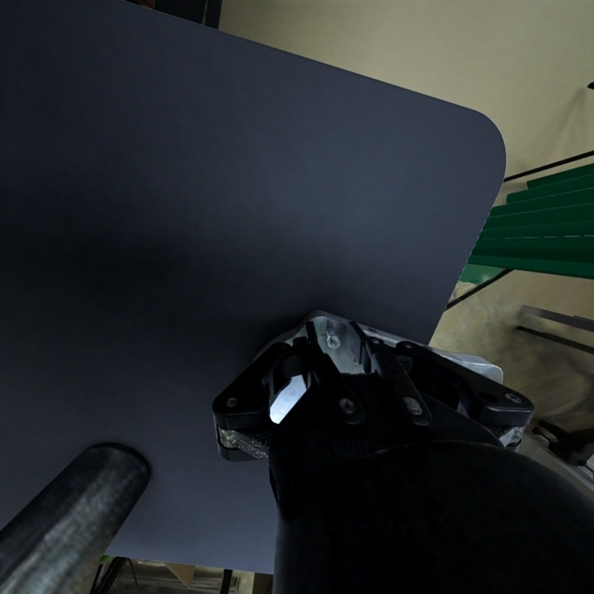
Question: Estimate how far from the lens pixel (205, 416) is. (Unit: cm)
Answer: 22.7 cm

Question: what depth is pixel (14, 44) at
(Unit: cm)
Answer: 13.7 cm

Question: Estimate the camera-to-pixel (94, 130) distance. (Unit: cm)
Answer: 15.1 cm

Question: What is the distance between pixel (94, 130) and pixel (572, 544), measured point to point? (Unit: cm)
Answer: 30.0 cm

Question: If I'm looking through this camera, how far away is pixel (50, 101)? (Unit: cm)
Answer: 14.6 cm

